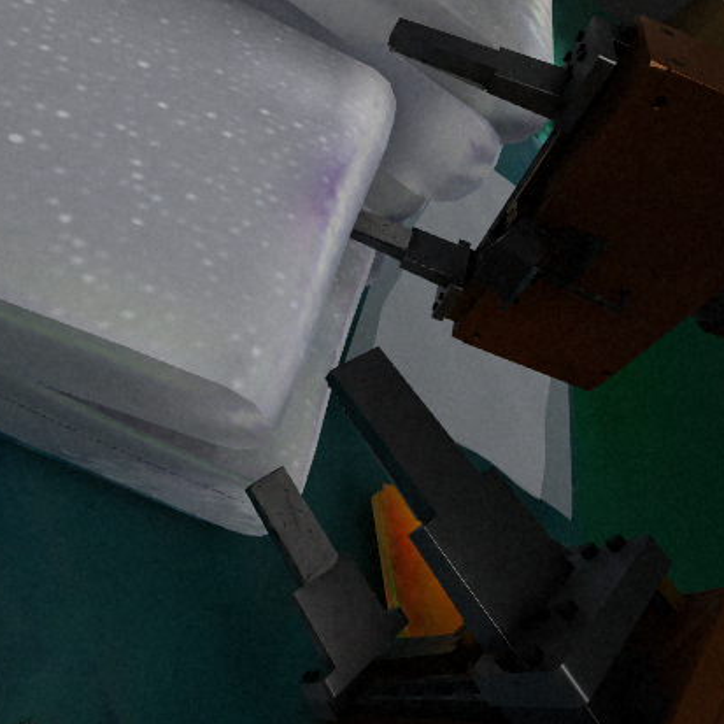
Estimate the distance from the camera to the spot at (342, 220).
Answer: roughly 21.8 centimetres
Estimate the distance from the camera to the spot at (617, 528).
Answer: roughly 175.6 centimetres
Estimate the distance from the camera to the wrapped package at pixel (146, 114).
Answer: roughly 19.6 centimetres
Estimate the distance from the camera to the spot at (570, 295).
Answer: roughly 23.3 centimetres
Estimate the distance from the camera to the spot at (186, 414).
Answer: roughly 17.5 centimetres
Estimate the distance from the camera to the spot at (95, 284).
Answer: roughly 15.2 centimetres
